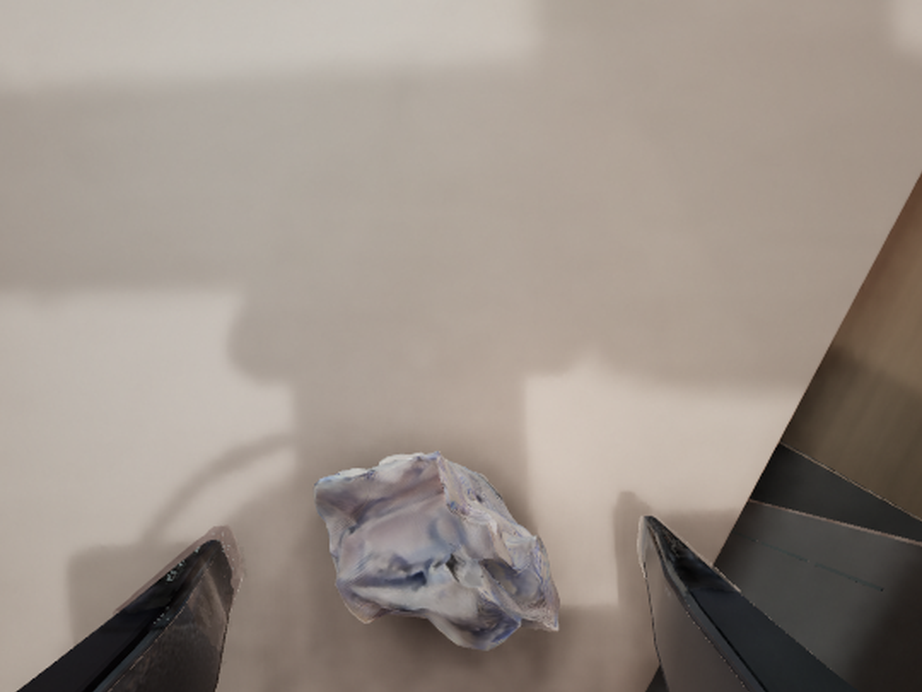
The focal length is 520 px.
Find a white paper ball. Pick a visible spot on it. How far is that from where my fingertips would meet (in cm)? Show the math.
Where the fingertips would meet: pixel (439, 547), depth ≈ 10.6 cm
White paper ball: pixel (385, 562), depth ≈ 9.5 cm
Ahead = object depth − fingertip depth = 9.5 − 10.6 = -1.1 cm
Right of the fingertips ≈ -0.8 cm
Down from the fingertips ≈ -0.1 cm
Straight-line distance = √(ahead² + right² + down²) = √((-1.1)² + (-0.8)² + (-0.1)²) = 1.4 cm
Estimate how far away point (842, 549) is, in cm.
42.8
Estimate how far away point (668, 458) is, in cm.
12.3
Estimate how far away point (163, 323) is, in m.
0.120
